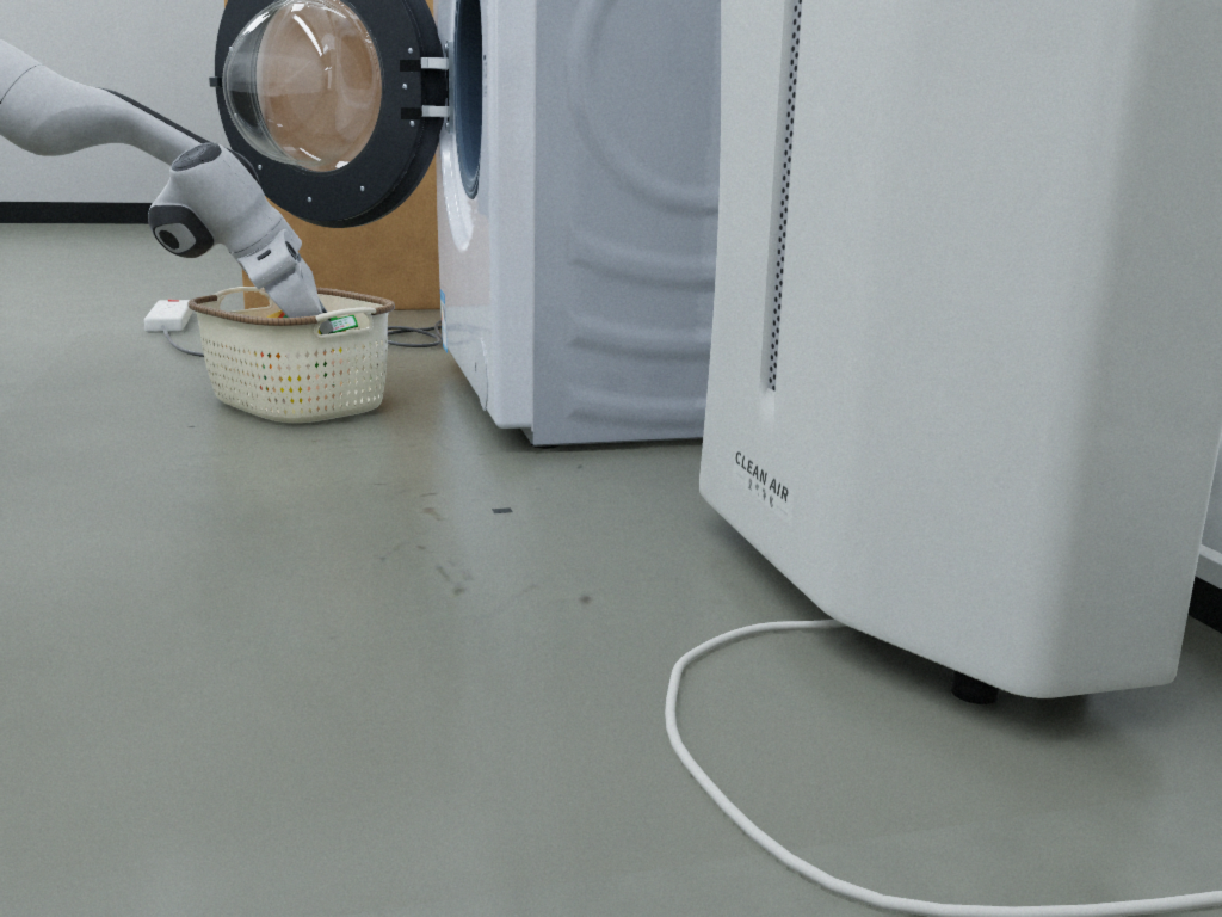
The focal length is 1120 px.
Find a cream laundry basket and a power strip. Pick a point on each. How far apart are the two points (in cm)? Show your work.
Cream laundry basket: pixel (250, 322), depth ≈ 150.3 cm
Power strip: pixel (159, 315), depth ≈ 220.4 cm
Gap across the image ≈ 41.6 cm
Depth gap = 220.4 - 150.3 = 70.1 cm
Distance = √(gap across the image² + depth gap²) = √(41.6² + 70.1²) = 81.5 cm
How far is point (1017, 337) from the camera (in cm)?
74.0
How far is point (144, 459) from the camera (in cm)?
139.2
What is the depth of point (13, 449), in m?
1.416
